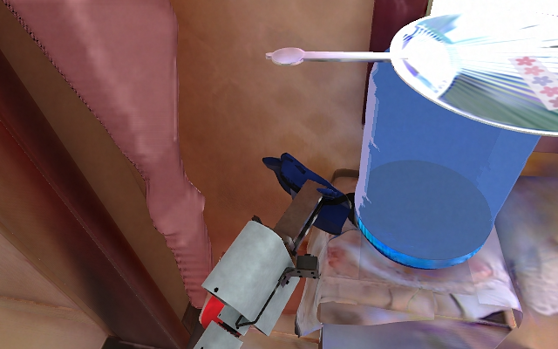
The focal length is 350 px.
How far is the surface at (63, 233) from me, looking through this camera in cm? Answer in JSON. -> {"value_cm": 78}
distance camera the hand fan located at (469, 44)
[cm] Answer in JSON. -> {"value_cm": 42}
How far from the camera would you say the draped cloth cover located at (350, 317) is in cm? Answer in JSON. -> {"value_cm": 53}
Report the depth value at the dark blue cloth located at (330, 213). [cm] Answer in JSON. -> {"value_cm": 51}
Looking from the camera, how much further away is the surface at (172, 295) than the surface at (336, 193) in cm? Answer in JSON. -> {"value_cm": 68}
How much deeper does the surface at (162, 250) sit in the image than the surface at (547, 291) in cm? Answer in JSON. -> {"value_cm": 54}
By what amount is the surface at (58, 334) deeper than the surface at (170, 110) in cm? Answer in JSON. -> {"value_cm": 80}
